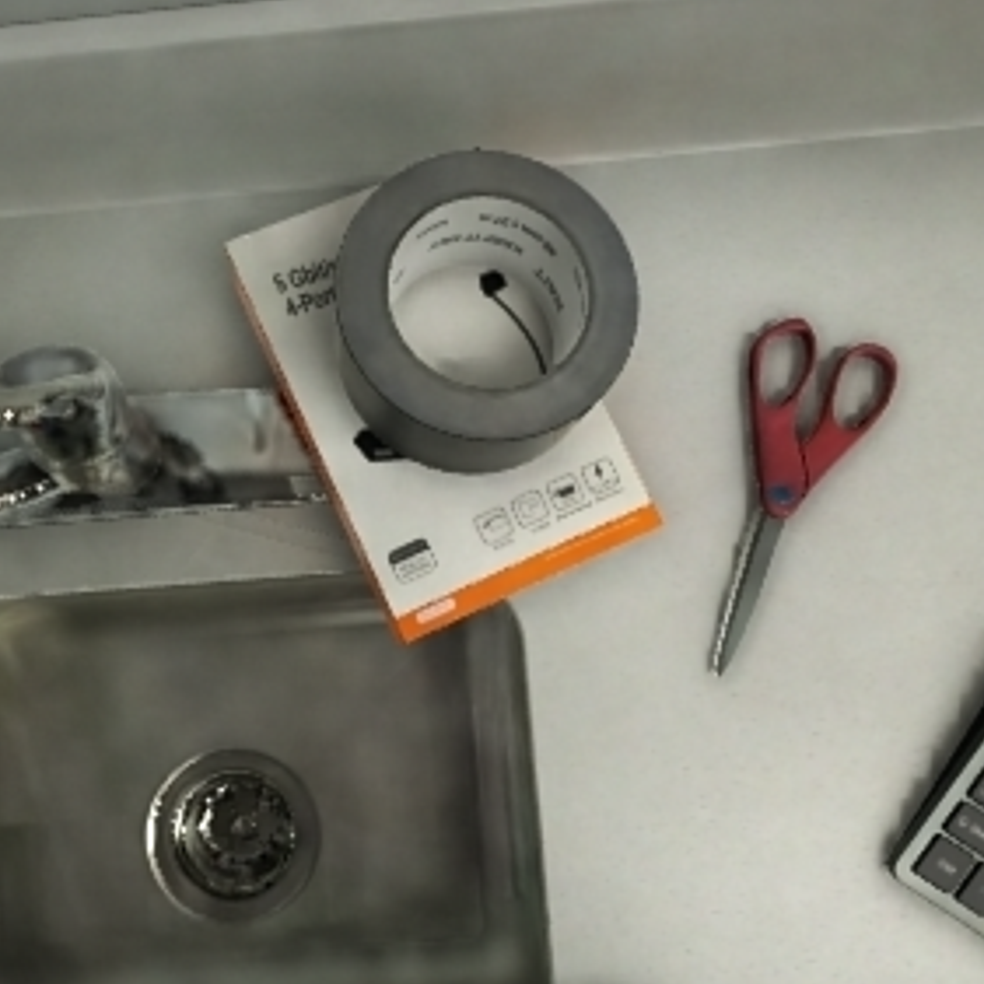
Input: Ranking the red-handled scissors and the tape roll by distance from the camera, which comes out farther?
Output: the red-handled scissors
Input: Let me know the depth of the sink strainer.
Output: 0.555 m
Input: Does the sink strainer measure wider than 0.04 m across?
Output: yes
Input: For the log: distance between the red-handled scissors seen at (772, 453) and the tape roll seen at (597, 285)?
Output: 0.138 m
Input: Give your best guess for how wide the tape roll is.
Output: 0.114 m
